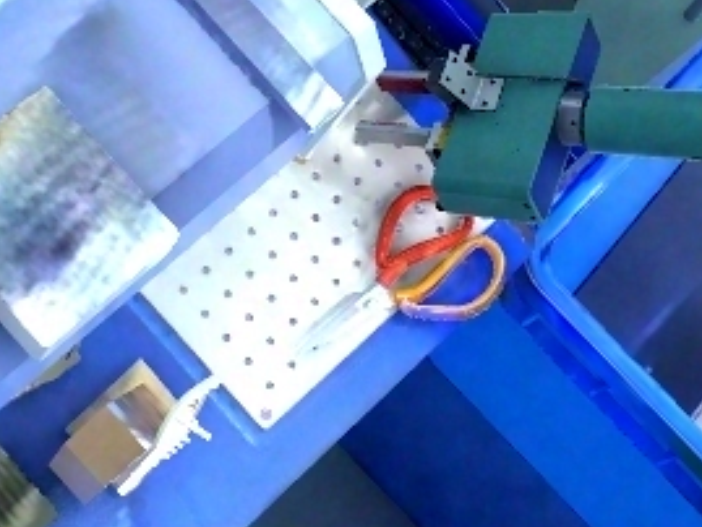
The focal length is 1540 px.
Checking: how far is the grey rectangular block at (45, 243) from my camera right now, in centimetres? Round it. 69
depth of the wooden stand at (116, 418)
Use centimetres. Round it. 96
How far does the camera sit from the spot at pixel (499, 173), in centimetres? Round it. 106
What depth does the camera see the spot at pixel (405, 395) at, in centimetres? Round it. 168
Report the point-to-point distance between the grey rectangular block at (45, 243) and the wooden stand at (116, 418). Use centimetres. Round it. 29
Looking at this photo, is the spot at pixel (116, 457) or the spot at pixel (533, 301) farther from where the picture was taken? spot at pixel (533, 301)
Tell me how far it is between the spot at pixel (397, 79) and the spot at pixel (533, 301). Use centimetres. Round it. 25
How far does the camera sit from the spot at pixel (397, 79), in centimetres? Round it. 116
